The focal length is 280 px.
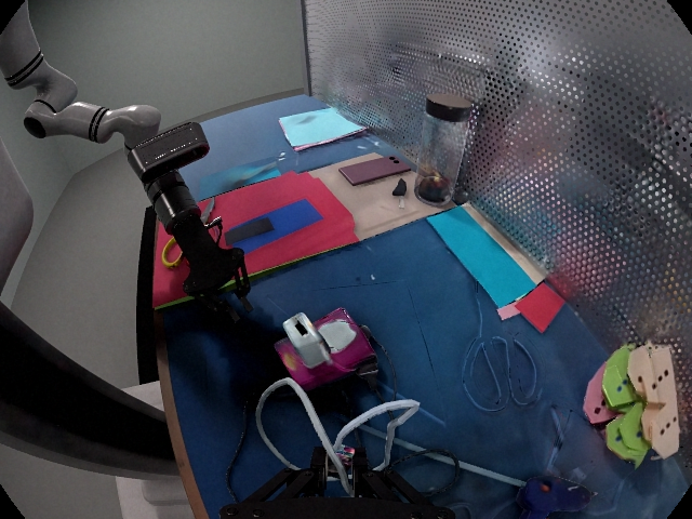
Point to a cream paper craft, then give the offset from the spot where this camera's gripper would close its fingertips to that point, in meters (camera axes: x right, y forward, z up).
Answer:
(653,354), offset (0.375, 0.044, 0.003)

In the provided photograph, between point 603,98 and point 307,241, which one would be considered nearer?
point 603,98

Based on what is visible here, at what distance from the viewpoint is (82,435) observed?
0.793ft

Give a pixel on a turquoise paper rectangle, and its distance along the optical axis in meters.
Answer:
[505, 277], 0.397 meters

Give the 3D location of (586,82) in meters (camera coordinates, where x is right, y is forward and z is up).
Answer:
(0.296, 0.211, 0.218)

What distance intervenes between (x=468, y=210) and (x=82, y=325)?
1.973 meters

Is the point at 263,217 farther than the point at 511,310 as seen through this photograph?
Yes

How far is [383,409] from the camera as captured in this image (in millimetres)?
126

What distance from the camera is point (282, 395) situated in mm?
294

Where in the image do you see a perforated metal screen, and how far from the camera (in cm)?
(589, 325), 31.9 cm

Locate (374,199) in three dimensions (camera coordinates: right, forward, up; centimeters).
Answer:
(5.4, 53.1, 11.4)

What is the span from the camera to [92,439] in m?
0.258

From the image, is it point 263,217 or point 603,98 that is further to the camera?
point 263,217

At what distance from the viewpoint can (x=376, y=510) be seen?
0.261 feet

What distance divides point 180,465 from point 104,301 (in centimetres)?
163.0

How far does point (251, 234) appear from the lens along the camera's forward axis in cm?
46.5

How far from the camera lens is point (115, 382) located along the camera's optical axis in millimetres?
954

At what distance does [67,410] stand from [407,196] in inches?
27.86

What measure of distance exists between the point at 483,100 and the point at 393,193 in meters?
0.247

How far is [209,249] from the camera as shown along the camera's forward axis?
1.063 feet
